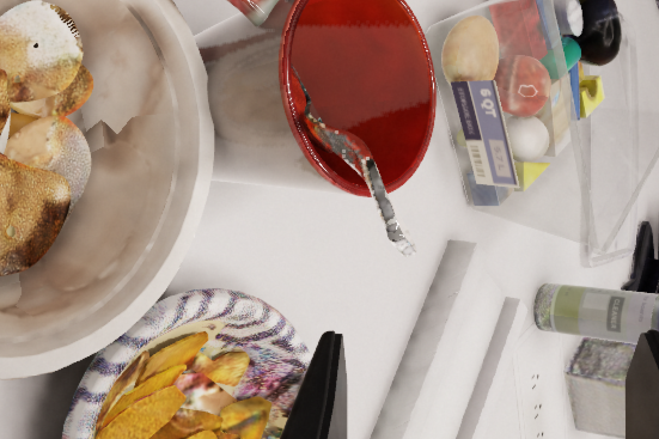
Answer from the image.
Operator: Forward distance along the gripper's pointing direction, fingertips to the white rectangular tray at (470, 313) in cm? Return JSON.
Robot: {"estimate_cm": 30.2}
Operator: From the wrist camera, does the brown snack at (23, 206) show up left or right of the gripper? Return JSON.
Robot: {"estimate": "left"}
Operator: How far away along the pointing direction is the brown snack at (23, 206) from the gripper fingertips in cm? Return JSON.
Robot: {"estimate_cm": 11.1}
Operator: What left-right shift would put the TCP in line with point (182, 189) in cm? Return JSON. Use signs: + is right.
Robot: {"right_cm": -9.8}
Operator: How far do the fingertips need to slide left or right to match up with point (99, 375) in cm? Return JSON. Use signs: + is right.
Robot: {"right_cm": -13.2}
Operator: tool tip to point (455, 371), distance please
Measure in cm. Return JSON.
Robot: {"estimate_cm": 38.8}
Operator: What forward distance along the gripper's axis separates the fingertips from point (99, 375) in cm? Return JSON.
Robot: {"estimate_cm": 8.1}
